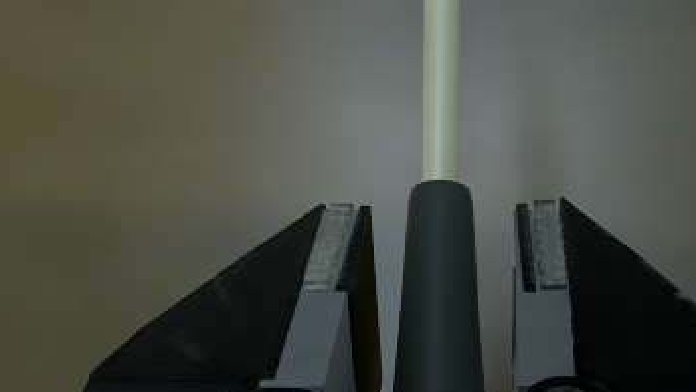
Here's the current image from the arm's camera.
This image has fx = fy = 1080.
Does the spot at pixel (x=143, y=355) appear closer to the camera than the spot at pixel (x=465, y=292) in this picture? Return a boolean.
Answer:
True
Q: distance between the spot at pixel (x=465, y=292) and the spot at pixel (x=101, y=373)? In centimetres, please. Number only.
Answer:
4.5
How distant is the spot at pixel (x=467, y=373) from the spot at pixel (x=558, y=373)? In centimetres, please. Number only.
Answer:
2.8
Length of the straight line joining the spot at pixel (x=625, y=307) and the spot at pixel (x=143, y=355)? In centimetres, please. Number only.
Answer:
4.8
